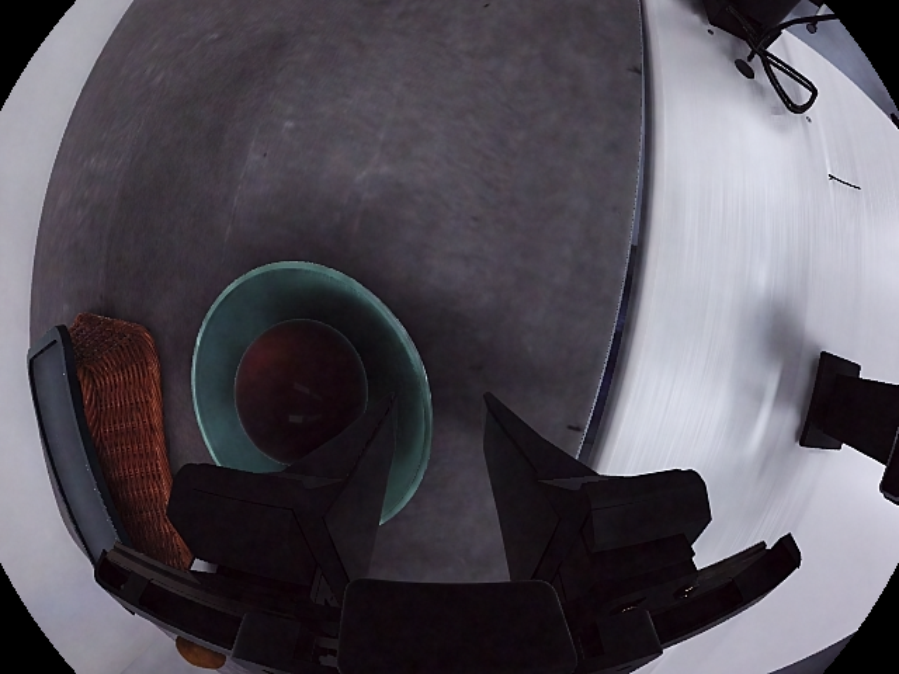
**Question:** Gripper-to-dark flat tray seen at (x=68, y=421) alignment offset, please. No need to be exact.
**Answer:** Left 31 centimeters and down 5 centimeters

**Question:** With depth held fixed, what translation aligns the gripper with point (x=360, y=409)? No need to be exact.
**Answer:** Left 3 centimeters and down 1 centimeter

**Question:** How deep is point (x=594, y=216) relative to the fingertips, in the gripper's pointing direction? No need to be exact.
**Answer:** 6 centimeters

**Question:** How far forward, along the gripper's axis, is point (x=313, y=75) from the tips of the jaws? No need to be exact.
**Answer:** 13 centimeters

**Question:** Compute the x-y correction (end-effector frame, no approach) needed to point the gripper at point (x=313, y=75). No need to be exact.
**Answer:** Left 8 centimeters and up 17 centimeters

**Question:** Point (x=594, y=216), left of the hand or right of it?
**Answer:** Right

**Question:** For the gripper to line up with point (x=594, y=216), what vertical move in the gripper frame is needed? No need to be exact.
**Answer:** Up 7 centimeters

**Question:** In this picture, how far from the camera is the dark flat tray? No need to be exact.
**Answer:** 15 centimeters

